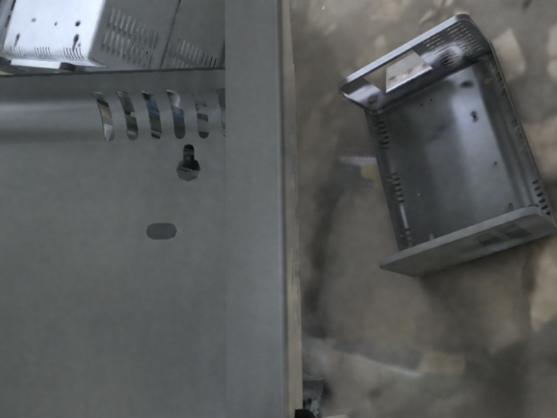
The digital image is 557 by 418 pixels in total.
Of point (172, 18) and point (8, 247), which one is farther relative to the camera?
point (172, 18)

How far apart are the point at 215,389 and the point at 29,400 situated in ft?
0.20

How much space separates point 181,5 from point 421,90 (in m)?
0.36

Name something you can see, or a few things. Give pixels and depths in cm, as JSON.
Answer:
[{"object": "grey metal chassis", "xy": [476, 199], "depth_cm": 72.7}]

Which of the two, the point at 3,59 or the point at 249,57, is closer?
the point at 249,57

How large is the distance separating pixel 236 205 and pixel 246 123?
0.50 inches

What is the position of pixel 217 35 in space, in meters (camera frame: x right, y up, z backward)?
(-0.092, 0.263, -0.880)

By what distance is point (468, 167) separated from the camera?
74.2 cm

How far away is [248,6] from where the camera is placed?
0.09m

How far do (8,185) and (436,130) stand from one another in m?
0.66

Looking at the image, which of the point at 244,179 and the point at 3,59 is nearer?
the point at 244,179

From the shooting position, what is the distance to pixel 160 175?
199 millimetres

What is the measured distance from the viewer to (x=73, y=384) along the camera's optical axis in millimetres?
191

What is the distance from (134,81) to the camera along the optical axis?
180mm

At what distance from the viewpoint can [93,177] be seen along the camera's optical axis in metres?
0.20

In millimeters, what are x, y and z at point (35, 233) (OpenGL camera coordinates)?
(-83, -8, -198)

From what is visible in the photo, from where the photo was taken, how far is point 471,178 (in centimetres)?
73.7

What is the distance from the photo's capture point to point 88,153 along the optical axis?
0.20 meters
